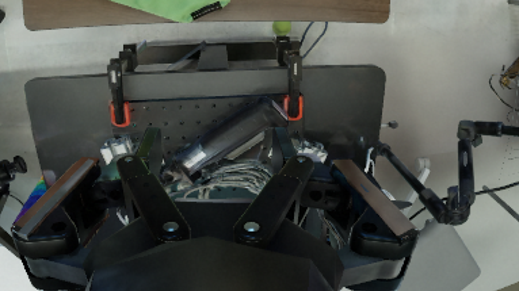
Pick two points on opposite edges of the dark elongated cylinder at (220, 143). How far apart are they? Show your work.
Physical size ≈ 5.5 cm
Edges: (211, 128), (230, 159)
Apparent size = √((230 − 211)² + (159 − 128)²) = 36 px
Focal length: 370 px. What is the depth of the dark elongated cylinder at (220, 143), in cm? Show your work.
Distance from the camera = focal length × physical size / apparent size = 370 × 5.5 / 36 = 56.5 cm
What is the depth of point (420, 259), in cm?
102.4
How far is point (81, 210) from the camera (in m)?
0.158
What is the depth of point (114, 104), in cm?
53.5
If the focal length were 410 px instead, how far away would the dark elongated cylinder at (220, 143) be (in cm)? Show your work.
Distance from the camera = focal length × physical size / apparent size = 410 × 5.5 / 36 = 62.6 cm
